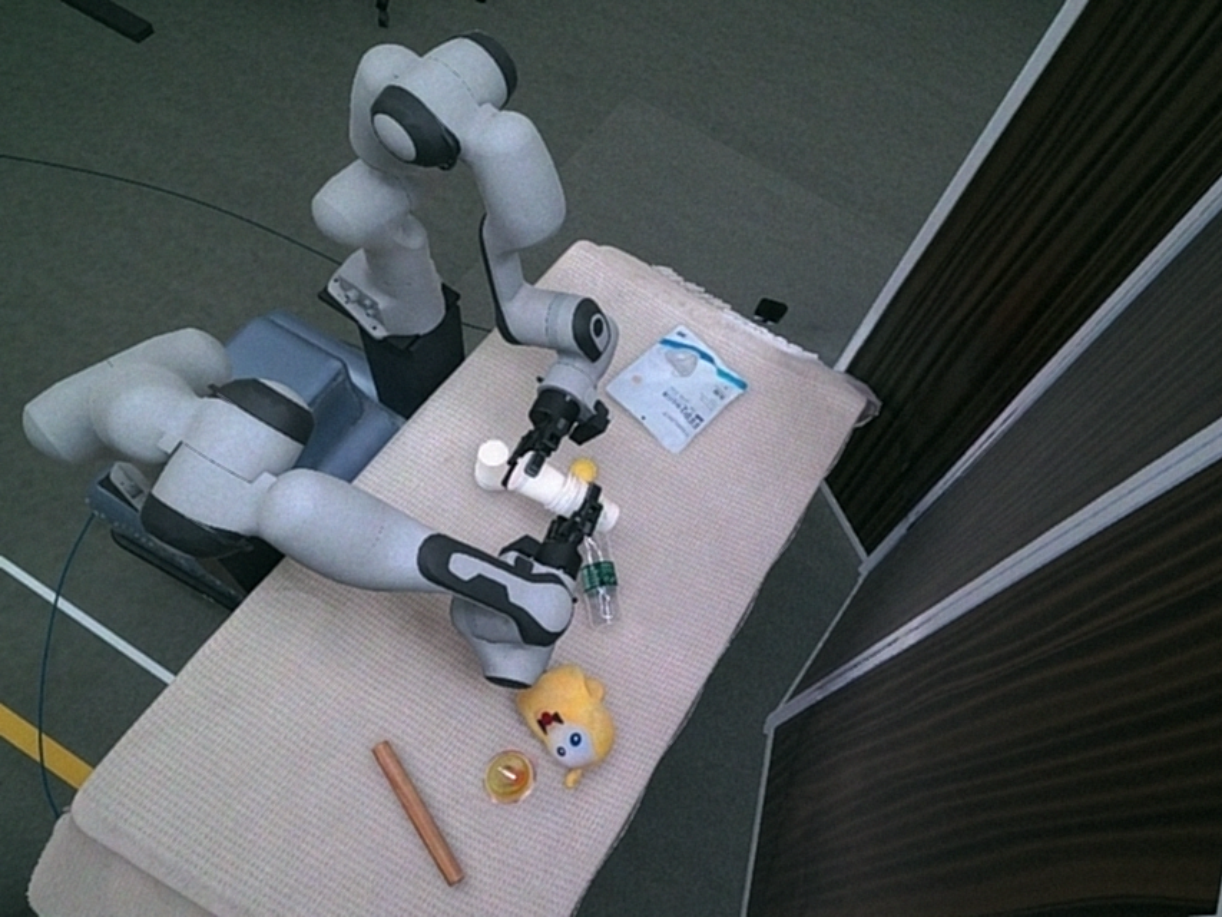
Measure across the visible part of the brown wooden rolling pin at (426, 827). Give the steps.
Actual size: about 24.1 cm
Endpoints: (378, 743), (458, 882)
Apparent size = sqrt((458 - 378)^2 + (882 - 743)^2) = 160 px
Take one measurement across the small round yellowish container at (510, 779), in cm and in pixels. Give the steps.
Actual size: about 8.6 cm
Endpoints: (510, 749), (510, 804)
Apparent size = 804 - 749 = 55 px
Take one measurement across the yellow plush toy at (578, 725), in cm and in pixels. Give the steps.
Actual size: about 16.2 cm
Endpoints: (547, 673), (600, 762)
Apparent size = sqrt((600 - 547)^2 + (762 - 673)^2) = 104 px
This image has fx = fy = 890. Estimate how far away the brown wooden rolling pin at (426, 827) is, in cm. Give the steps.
Distance = focal length * actual size / apparent size = 890 * 24.1 / 160 = 134.1 cm
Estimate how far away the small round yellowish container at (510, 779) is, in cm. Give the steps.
Distance = focal length * actual size / apparent size = 890 * 8.6 / 55 = 139.2 cm
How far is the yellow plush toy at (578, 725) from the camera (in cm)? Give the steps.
Distance = focal length * actual size / apparent size = 890 * 16.2 / 104 = 138.6 cm
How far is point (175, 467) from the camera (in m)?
0.971
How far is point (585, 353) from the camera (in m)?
1.450
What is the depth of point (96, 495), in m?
1.815
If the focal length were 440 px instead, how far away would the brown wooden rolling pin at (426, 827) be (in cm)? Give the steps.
Distance = focal length * actual size / apparent size = 440 * 24.1 / 160 = 66.3 cm
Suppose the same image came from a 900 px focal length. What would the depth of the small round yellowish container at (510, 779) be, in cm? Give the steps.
Distance = focal length * actual size / apparent size = 900 * 8.6 / 55 = 140.7 cm
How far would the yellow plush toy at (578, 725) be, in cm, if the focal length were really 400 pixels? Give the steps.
Distance = focal length * actual size / apparent size = 400 * 16.2 / 104 = 62.3 cm
